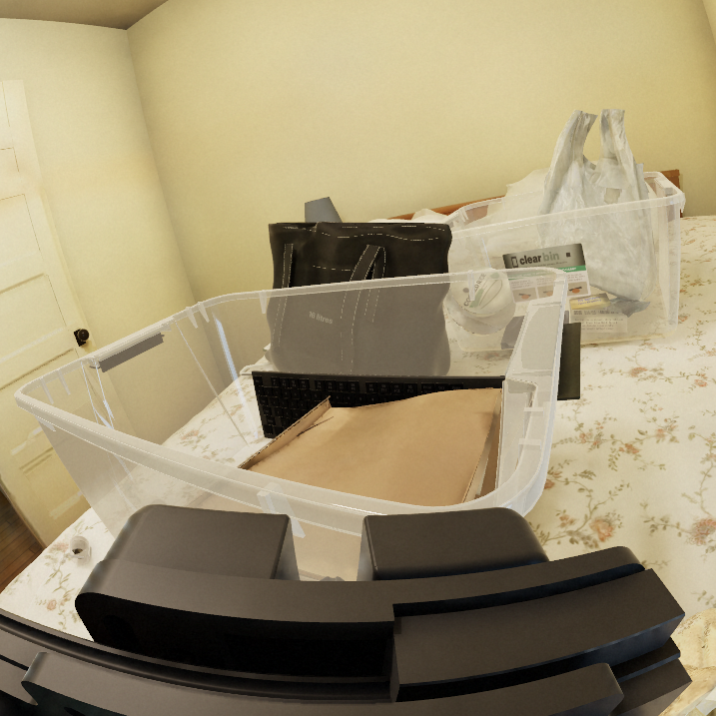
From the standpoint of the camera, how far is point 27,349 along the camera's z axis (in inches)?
53.83

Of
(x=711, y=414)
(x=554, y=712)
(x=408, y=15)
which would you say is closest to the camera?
(x=554, y=712)

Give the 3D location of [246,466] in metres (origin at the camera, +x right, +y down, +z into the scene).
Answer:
(-0.122, 0.122, 0.457)

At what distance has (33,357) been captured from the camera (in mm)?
1393

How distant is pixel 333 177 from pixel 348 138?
7.52 inches

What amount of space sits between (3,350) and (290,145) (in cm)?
152.9

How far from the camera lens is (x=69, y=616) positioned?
39.0 centimetres

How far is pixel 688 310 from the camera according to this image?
2.449ft

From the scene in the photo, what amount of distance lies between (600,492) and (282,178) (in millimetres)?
1863

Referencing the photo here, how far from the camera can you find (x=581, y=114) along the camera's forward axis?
2.563 ft

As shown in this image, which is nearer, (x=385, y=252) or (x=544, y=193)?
(x=385, y=252)

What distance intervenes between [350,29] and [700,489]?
192.6 centimetres

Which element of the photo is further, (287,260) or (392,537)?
(287,260)

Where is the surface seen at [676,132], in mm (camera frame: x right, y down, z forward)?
(1284, -843, 1210)

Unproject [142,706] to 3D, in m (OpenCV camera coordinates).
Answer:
(-0.015, 0.027, 0.022)

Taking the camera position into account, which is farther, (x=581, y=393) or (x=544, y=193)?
(x=544, y=193)

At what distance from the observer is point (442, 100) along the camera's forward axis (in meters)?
1.490

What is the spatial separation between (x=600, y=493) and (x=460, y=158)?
150.0 cm

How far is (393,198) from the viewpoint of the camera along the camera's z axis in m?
1.752

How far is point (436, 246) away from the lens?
2.197 feet

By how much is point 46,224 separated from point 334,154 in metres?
1.310

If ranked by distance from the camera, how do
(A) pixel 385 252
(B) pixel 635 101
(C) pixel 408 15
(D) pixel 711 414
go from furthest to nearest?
(C) pixel 408 15 > (B) pixel 635 101 > (A) pixel 385 252 > (D) pixel 711 414

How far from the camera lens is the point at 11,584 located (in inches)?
17.08
